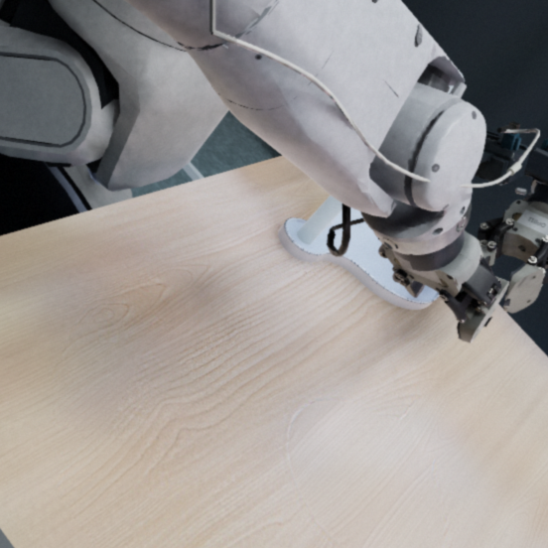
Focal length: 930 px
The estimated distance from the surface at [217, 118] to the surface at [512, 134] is fourteen inches.
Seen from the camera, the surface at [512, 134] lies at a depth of twenty-nine inches.
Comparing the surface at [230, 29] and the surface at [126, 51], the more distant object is the surface at [126, 51].
